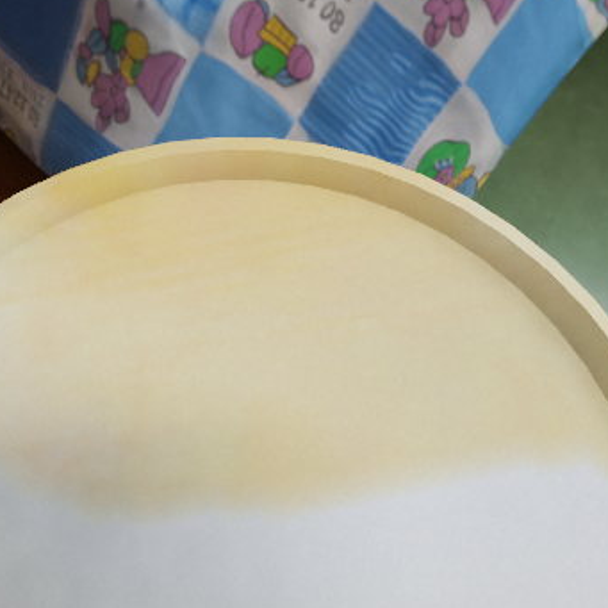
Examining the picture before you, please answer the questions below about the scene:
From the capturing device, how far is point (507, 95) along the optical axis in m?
0.191

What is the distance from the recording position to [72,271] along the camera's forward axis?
4.2 centimetres

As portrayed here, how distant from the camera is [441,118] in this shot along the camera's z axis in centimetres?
18.3

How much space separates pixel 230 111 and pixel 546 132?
6.93 inches

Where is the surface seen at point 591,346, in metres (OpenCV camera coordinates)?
(0.027, 0.006, 0.049)

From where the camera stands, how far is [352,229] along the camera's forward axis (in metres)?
0.051

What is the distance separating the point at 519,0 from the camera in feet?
0.599

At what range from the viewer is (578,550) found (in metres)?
0.040

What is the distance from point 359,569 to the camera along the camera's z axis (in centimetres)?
3.5

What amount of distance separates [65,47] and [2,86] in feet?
0.123

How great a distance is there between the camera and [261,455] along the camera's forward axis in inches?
1.50

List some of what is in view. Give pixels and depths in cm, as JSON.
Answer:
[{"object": "cream tub", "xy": [193, 567], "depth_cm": 3.2}]

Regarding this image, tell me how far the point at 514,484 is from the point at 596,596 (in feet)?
0.038

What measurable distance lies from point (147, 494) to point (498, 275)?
42mm

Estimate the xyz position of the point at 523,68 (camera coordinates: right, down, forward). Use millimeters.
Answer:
(70, -73, 192)
